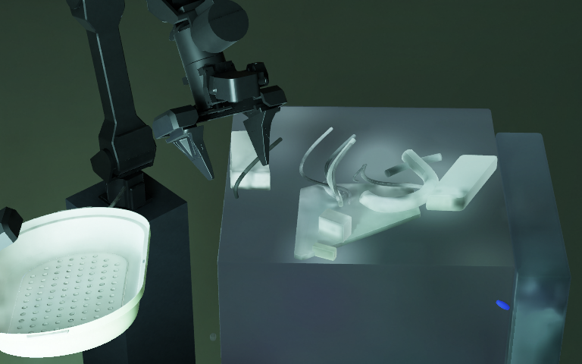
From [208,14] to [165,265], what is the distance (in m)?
0.628

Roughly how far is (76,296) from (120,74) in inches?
18.71

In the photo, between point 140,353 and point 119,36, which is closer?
point 119,36

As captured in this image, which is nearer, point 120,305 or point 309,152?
point 120,305

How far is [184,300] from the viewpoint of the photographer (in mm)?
2474

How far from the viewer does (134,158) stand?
2276 mm

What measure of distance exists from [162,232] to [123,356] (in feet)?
0.775

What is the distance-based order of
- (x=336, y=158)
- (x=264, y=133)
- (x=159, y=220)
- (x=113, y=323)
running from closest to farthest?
(x=113, y=323) < (x=264, y=133) < (x=159, y=220) < (x=336, y=158)

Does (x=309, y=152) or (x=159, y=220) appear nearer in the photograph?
(x=159, y=220)

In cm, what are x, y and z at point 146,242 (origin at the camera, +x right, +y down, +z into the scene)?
(-18.6, 7.8, 190.0)

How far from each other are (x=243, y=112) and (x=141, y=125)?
29.3 centimetres

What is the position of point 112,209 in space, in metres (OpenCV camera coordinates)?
(-0.240, 0.037, 1.981)

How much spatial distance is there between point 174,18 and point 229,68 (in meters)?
0.101

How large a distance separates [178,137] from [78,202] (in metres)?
0.485

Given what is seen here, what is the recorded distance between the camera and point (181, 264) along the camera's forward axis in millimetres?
2427

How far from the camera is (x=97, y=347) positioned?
8.244ft

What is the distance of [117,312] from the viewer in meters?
1.739

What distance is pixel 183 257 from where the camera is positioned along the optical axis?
2.422m

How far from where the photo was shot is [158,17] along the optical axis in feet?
6.467

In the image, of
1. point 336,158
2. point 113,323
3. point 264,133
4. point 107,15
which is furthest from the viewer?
point 336,158

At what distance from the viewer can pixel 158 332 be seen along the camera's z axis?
2.463m

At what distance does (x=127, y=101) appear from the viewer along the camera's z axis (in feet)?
7.400

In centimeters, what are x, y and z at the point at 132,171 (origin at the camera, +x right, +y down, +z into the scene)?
(-25.0, -1.7, 232.1)
